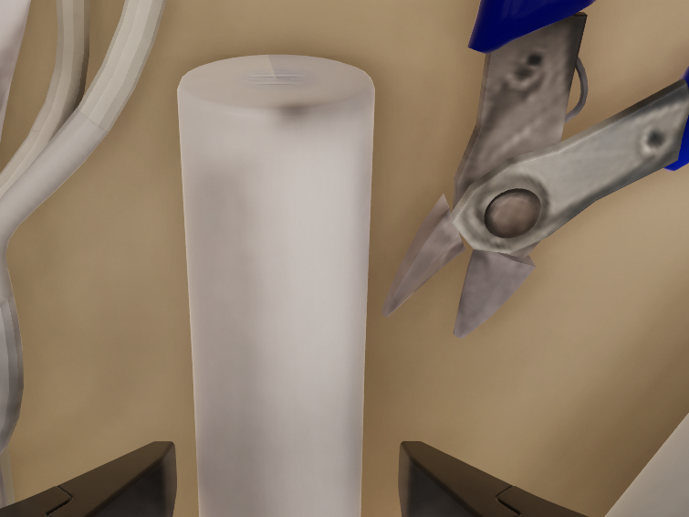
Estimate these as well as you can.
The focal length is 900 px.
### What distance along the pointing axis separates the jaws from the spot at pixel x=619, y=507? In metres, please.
Something like 0.006 m.

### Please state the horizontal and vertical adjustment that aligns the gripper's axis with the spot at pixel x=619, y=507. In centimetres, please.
Move the gripper 6.6 cm right and 1.5 cm down.

